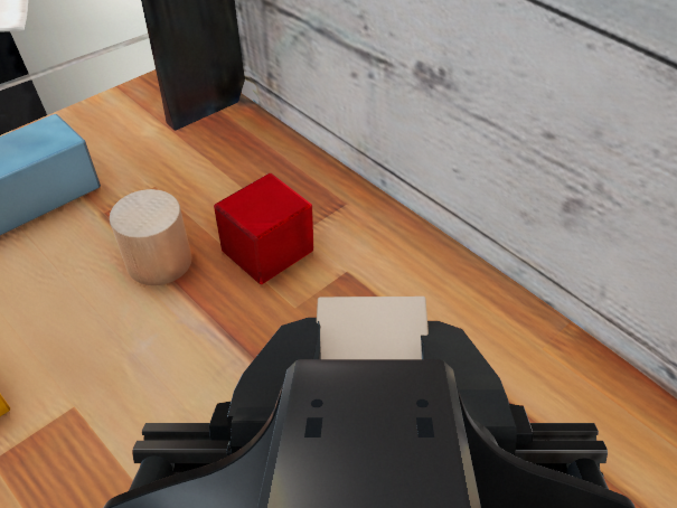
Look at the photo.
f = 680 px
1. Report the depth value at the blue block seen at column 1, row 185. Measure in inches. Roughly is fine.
12
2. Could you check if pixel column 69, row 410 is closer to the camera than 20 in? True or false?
true
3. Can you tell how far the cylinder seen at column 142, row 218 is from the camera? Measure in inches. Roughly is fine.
11
